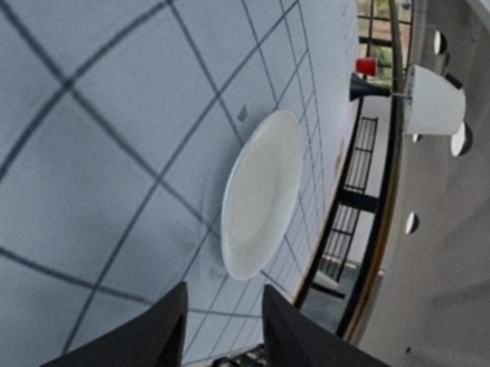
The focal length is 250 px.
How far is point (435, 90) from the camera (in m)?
0.474
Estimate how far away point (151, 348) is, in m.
0.051
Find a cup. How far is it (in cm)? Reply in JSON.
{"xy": [364, 66], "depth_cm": 67.5}
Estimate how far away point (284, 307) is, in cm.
7.6
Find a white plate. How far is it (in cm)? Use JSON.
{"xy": [252, 236], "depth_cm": 24.4}
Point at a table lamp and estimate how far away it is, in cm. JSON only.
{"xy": [431, 109], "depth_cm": 49.4}
